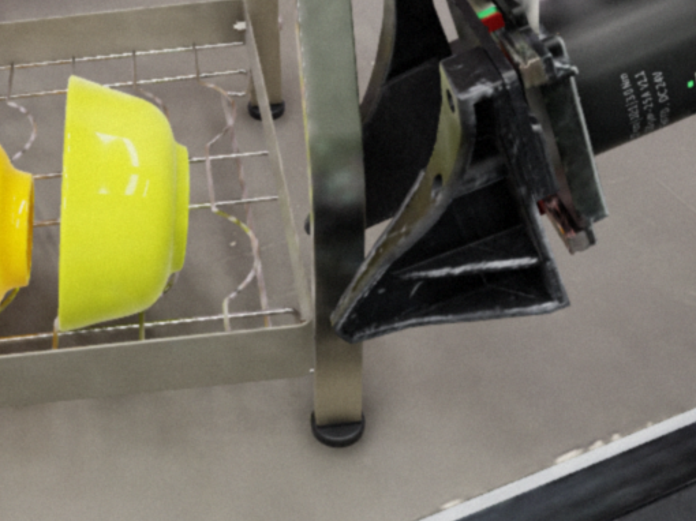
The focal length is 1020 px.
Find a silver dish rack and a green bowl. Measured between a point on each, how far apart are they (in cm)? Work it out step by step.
Silver dish rack: at (324, 122), depth ≈ 36.4 cm
Green bowl: at (141, 191), depth ≈ 41.0 cm
Difference in the image plane ≈ 7.3 cm
Depth difference = 41.0 - 36.4 = 4.6 cm
Distance = √(difference in the image plane² + depth difference²) = √(7.3² + 4.6²) = 8.6 cm
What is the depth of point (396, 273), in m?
0.352
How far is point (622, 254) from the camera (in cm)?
53.2
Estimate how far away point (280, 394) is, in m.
0.476
